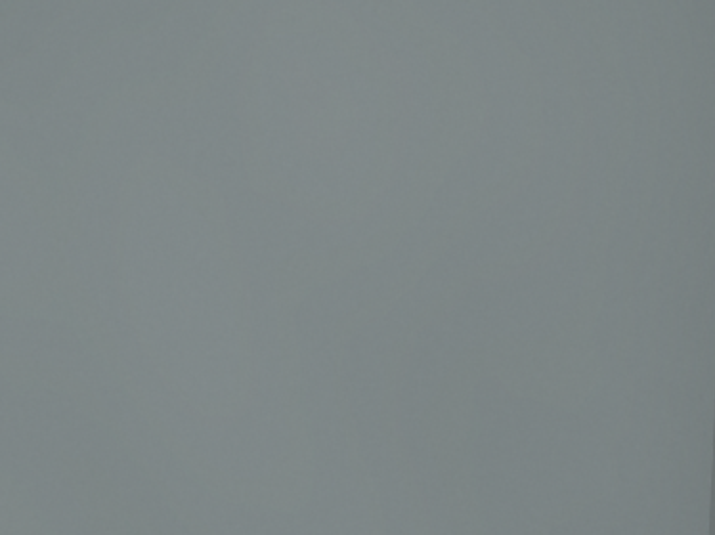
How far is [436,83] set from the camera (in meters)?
1.17

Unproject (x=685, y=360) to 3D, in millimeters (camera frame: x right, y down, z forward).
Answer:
(78, 22, 1120)

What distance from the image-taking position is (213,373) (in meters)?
1.33

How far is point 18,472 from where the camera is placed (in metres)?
1.46

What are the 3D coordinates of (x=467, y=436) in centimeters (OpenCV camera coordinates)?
(2.9, 4.4, 122.1)

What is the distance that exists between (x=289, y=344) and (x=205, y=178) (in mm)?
51

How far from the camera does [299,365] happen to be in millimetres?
1283

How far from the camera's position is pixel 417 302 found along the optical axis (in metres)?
1.22

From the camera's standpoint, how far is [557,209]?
114.3 cm

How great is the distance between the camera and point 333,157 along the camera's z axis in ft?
4.02

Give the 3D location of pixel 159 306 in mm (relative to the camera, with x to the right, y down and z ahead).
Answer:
(-57, 11, 1340)

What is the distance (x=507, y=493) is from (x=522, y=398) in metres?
0.04

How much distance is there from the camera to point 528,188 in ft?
3.77

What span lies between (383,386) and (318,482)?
0.06 metres

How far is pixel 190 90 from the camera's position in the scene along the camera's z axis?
1.28 meters
